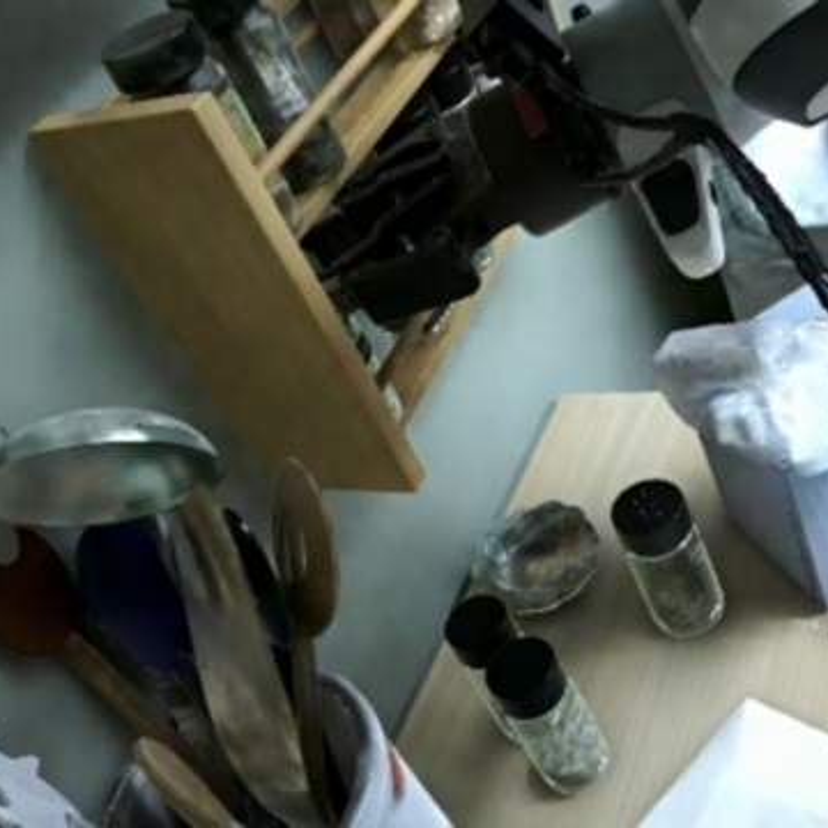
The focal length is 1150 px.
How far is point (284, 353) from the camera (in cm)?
54.9
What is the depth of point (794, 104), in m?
0.433
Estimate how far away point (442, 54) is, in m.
0.671
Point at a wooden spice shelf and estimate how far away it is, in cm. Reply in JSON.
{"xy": [185, 221], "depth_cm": 50.5}
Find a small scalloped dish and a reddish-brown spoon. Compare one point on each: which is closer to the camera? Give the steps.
Small scalloped dish: at (560, 537), depth: about 80.1 cm
Reddish-brown spoon: at (42, 587), depth: about 50.6 cm
Depths: 50.6 < 80.1
Answer: reddish-brown spoon
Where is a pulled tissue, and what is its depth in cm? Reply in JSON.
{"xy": [716, 387], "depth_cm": 66.5}
